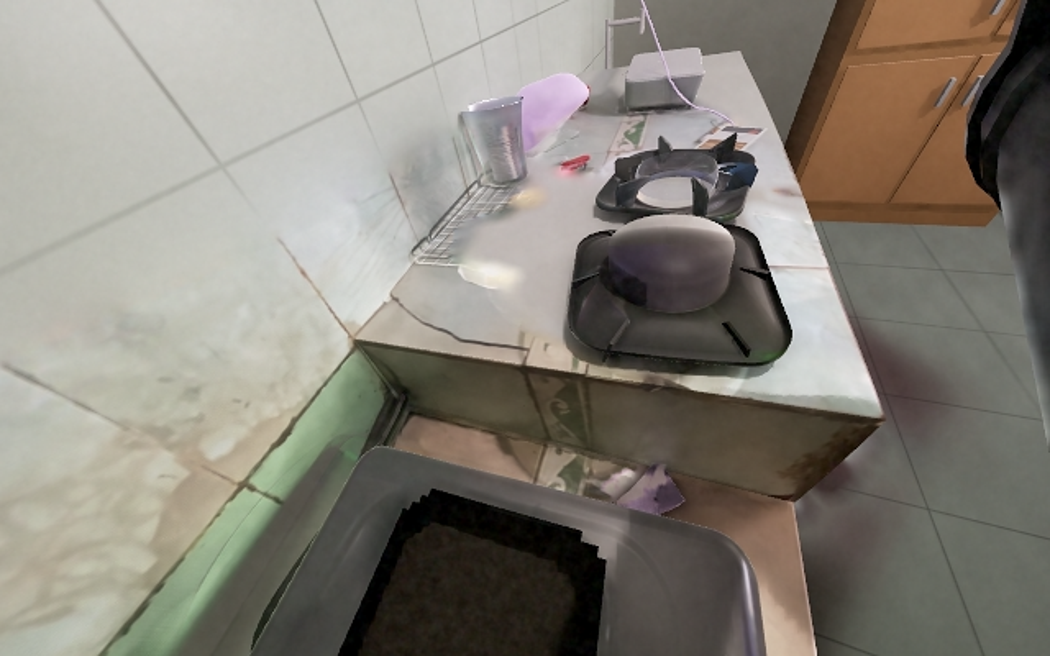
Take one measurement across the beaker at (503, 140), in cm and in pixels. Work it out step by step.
True size ≈ 10.2 cm
Endpoints: (472, 143), (523, 139)
Size in pixels = √((523 - 472)² + (143 - 139)²) = 51 px
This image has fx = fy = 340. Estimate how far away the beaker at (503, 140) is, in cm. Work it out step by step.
Depth = focal length × true size / size in pixels = 340 × 10.2 / 51 = 68.0 cm
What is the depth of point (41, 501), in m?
0.24
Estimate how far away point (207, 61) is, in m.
0.30
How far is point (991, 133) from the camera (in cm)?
9.8
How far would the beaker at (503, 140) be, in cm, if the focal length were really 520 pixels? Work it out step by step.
Depth = focal length × true size / size in pixels = 520 × 10.2 / 51 = 104.0 cm
